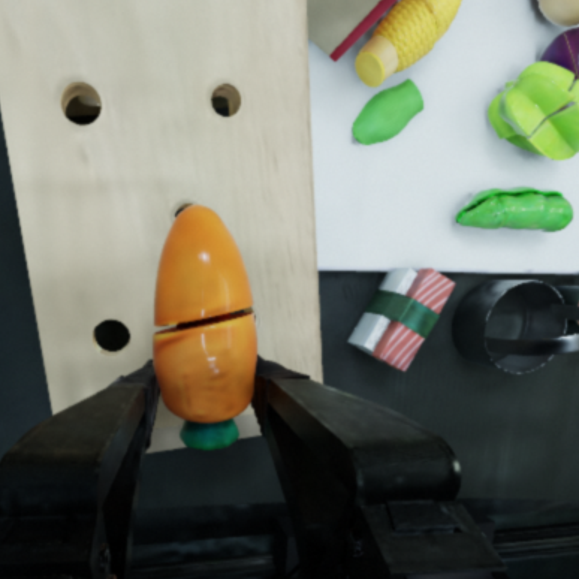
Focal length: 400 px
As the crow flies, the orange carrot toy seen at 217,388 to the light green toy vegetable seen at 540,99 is thirteen inches.
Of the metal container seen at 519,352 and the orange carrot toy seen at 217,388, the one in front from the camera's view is the orange carrot toy.
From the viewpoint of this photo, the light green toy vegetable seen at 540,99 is fourteen inches away.
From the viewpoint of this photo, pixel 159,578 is eleven inches away.
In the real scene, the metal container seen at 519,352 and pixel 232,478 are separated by nine inches, point to point.
